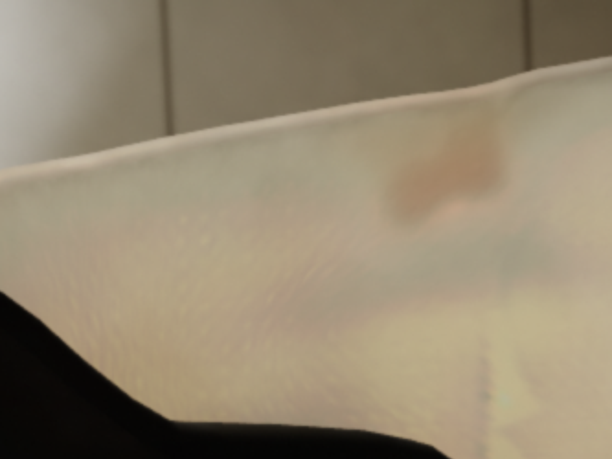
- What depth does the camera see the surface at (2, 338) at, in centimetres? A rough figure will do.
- ~9 cm.
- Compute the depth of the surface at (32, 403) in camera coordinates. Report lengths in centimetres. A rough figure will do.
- ~8 cm.
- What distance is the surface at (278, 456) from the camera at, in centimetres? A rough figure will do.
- ~9 cm.
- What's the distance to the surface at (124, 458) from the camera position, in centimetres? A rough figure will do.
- ~8 cm.
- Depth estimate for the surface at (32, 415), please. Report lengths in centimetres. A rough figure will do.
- ~8 cm.
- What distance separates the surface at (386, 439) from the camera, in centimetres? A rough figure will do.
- ~9 cm.
